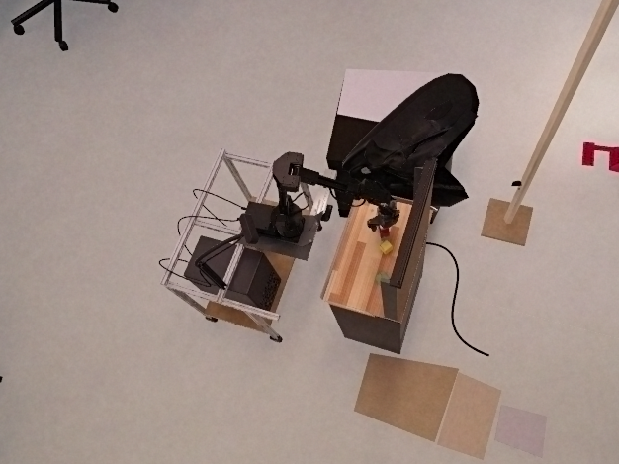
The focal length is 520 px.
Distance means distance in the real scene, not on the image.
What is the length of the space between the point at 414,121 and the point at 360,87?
28.6 cm

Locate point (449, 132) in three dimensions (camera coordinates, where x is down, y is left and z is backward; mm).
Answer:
(-345, -484, -1781)

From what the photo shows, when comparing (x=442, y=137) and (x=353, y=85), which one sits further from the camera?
(x=353, y=85)

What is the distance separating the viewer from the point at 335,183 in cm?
137.3

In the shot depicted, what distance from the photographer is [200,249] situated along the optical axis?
1.831 meters

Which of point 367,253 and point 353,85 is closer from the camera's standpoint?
point 367,253

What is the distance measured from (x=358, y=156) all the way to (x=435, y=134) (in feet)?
0.918

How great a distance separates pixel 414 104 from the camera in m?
1.855

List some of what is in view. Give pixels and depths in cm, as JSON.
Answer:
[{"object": "box", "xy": [369, 100], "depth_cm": 194.9}]

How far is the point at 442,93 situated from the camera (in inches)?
73.67

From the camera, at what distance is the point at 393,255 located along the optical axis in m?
1.637

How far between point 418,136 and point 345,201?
482mm

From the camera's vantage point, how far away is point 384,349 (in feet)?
6.729

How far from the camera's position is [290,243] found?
5.550ft

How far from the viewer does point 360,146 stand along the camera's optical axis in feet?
6.051

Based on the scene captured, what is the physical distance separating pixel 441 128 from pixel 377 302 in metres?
0.665

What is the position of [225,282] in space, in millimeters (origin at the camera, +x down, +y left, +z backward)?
(165, 274, -1693)

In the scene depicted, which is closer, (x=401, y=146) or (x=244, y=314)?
(x=401, y=146)
